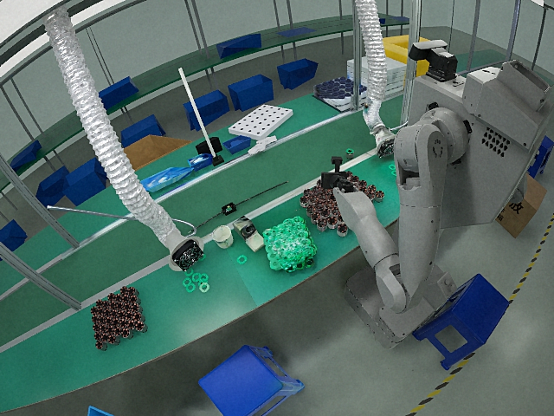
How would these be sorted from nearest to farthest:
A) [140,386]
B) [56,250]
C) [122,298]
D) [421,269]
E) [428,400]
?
1. [421,269]
2. [122,298]
3. [428,400]
4. [56,250]
5. [140,386]

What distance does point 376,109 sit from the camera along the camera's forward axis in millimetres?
1282

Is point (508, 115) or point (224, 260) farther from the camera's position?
point (224, 260)

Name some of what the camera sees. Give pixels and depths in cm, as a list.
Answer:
- blue plastic stool (241, 395): 97.2 cm
- silver flexible duct (370, 29): 100.4 cm
- foam tray (266, 123): 169.1 cm

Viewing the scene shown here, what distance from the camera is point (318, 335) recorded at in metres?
1.531

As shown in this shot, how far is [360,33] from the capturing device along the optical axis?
132.2cm

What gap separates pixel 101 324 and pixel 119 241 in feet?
1.663

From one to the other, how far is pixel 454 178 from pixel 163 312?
1170 millimetres

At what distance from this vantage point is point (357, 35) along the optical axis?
1329 mm

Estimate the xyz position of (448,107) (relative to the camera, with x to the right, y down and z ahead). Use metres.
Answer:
(0.452, -0.263, 0.559)

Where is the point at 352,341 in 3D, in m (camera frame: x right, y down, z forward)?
(0.476, 0.835, 1.471)

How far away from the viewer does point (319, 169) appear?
1408 millimetres

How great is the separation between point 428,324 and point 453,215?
0.897m

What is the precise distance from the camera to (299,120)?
1.730 m

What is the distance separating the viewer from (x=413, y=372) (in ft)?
4.121

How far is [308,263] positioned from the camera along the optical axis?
1044mm

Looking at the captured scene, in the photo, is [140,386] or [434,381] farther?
[140,386]

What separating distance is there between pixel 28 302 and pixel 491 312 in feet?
8.792
